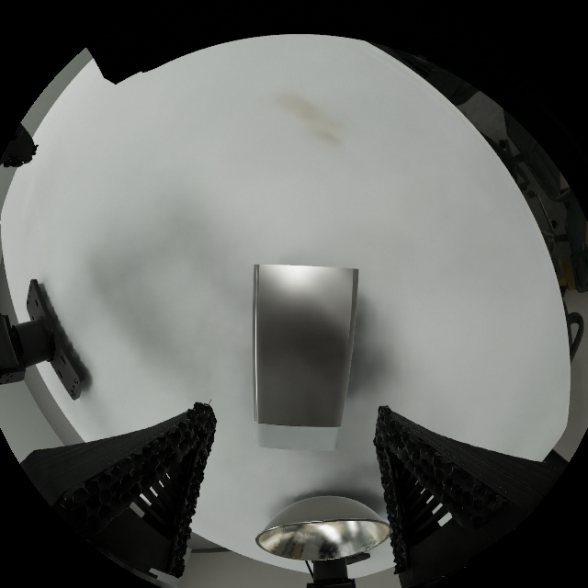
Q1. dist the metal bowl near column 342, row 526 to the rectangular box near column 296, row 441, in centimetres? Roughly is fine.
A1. The metal bowl near column 342, row 526 and the rectangular box near column 296, row 441 sit about 27 cm from each other.

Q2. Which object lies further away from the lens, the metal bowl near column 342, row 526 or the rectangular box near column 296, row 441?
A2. Checking the metal bowl near column 342, row 526 against the rectangular box near column 296, row 441, the farther from the camera turns out to be the metal bowl.

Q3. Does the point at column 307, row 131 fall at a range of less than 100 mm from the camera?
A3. nope

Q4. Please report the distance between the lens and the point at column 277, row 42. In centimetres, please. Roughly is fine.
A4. The point at column 277, row 42 lies at roughly 15 cm from the camera.

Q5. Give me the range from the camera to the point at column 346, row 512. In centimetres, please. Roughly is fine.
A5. The camera is separated from the point at column 346, row 512 by 15 cm.

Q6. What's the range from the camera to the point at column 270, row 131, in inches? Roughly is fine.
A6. The point at column 270, row 131 lies at roughly 7 in from the camera.

